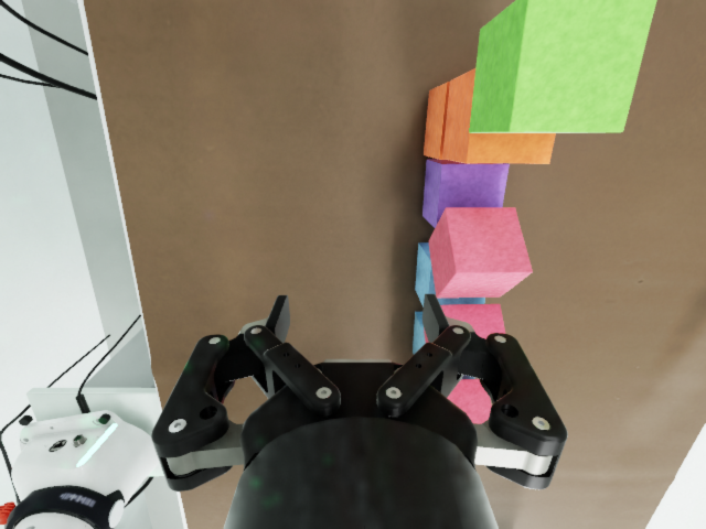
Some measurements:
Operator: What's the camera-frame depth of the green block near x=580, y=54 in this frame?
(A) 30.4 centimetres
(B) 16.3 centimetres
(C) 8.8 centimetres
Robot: (B) 16.3 centimetres
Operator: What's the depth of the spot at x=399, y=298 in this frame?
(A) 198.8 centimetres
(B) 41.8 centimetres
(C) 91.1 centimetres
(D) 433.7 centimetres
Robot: (B) 41.8 centimetres
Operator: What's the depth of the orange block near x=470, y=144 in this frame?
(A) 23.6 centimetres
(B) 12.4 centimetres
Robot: (A) 23.6 centimetres
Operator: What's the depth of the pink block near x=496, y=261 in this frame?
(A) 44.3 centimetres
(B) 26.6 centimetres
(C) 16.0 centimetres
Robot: (B) 26.6 centimetres
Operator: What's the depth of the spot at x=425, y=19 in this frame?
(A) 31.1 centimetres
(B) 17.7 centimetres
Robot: (A) 31.1 centimetres
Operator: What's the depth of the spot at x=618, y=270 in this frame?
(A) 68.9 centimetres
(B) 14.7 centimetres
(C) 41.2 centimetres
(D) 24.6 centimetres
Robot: (C) 41.2 centimetres
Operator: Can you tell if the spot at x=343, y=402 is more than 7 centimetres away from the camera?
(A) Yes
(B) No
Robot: (A) Yes
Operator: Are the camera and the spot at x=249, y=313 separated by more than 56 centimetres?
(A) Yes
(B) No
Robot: (B) No
